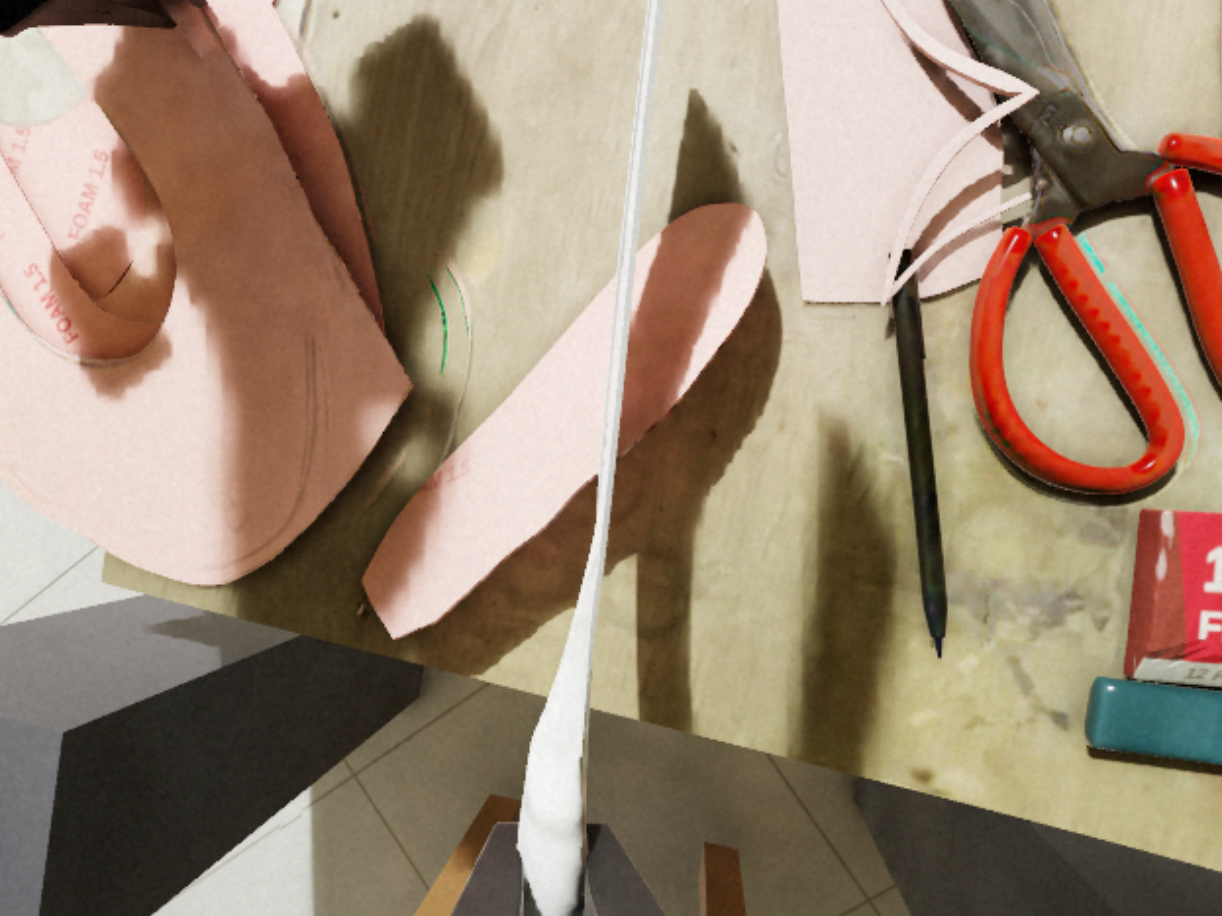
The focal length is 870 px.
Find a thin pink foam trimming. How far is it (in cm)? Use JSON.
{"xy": [991, 77], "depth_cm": 28.4}
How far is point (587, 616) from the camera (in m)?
0.122
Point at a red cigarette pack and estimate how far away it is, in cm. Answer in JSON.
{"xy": [1213, 616], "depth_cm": 28.2}
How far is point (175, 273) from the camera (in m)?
0.368
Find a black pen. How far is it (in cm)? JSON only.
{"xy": [918, 456], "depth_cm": 30.5}
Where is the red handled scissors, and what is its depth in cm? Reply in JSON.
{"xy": [1075, 153], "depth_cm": 29.0}
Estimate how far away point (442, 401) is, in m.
0.350
